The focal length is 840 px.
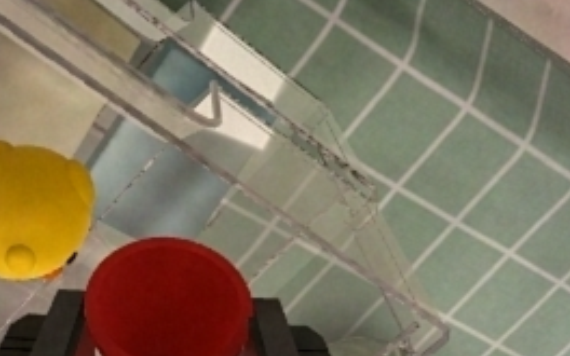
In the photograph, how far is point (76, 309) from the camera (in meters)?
0.139

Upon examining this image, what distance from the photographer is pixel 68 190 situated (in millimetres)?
196

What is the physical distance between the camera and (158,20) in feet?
0.699

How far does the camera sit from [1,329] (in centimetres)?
23.5

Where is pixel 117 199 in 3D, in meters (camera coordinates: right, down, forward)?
(-0.045, 0.006, 0.221)

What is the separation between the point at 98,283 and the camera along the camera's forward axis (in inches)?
5.54

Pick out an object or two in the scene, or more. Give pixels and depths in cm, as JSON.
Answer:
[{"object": "round yellow toy", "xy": [29, 206], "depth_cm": 18.8}, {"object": "small red tapered cylinder", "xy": [195, 313], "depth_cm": 15.8}]

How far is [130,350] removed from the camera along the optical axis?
16.4 cm

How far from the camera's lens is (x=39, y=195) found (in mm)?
191

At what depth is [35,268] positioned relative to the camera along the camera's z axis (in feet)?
0.635
